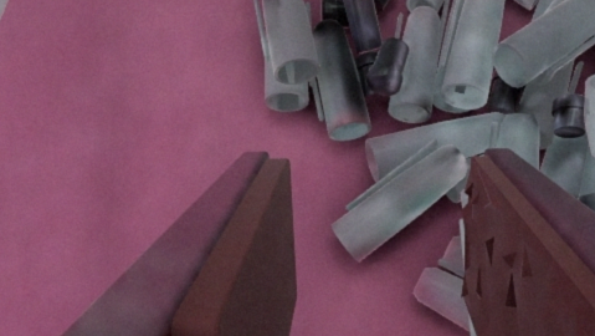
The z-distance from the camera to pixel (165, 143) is 5.7 in.
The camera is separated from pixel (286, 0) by 5.2 in.
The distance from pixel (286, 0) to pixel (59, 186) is 2.8 in.
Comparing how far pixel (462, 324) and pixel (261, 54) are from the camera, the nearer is pixel (462, 324).
